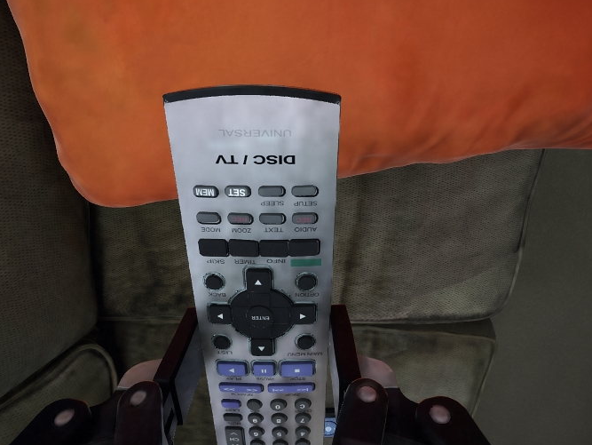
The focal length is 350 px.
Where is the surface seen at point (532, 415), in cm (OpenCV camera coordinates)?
(82.6, 67.4, 123.4)

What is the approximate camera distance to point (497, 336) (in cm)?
111.0

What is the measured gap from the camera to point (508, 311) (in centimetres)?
107.8

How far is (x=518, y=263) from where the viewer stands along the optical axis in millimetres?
491

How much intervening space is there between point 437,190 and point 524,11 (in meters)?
0.262

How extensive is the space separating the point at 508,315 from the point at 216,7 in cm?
121.2

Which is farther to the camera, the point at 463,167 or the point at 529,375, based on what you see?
the point at 529,375

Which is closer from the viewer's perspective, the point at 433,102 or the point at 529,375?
the point at 433,102

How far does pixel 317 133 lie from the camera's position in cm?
9.8

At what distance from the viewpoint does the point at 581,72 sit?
0.666 feet

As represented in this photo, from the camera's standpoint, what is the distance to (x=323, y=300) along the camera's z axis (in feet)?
0.409

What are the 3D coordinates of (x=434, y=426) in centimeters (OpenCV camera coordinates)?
(3.6, 5.3, 9.1)

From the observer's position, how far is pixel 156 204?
41.6 centimetres

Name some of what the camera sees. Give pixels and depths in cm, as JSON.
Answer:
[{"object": "grey remote controller", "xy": [242, 278], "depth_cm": 12.0}]

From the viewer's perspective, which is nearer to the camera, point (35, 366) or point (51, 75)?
point (51, 75)

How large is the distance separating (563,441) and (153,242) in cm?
162.3

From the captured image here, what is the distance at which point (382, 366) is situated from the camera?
4.54 inches

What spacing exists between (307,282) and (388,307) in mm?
405
